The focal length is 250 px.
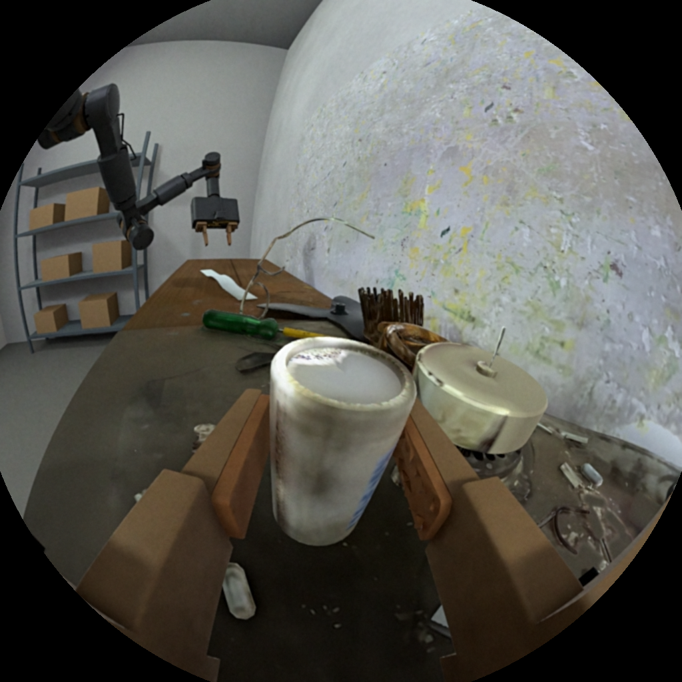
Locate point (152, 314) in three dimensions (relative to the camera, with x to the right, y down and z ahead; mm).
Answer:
(-312, -44, 335)

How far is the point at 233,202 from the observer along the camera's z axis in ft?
2.031

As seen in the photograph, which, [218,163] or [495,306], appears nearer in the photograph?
[495,306]

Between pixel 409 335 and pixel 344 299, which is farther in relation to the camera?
pixel 344 299

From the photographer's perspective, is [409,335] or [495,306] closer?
[409,335]

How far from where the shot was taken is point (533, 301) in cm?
23.3

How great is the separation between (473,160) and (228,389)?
1.402 ft

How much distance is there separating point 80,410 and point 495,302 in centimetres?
45.9

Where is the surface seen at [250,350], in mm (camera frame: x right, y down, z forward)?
(-103, 11, 271)

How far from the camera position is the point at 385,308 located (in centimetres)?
27.5

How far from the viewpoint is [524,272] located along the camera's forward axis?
0.239 metres

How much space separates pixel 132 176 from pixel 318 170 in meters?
0.592

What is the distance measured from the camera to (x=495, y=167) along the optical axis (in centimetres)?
23.9

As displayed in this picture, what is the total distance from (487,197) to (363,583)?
0.405 m

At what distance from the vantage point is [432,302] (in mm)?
381

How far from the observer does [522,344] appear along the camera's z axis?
0.252m

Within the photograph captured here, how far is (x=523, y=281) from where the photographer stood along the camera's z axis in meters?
0.243
